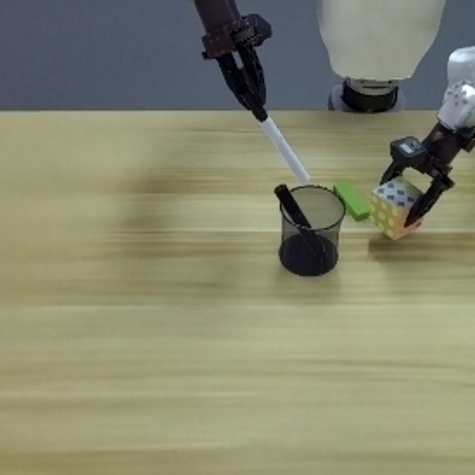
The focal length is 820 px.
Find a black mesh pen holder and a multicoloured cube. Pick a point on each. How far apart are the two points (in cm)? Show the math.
Black mesh pen holder: at (320, 208), depth ≈ 112.7 cm
Multicoloured cube: at (386, 204), depth ≈ 110.3 cm
Gap in the image plane ≈ 8.8 cm
Depth gap = 112.7 - 110.3 = 2.4 cm
Total distance = √(gap in the image plane² + depth gap²) = √(8.8² + 2.4²) = 9.1 cm
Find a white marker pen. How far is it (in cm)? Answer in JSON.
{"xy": [289, 156], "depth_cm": 103.3}
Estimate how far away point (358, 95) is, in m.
1.37
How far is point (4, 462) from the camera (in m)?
0.90
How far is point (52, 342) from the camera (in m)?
1.01
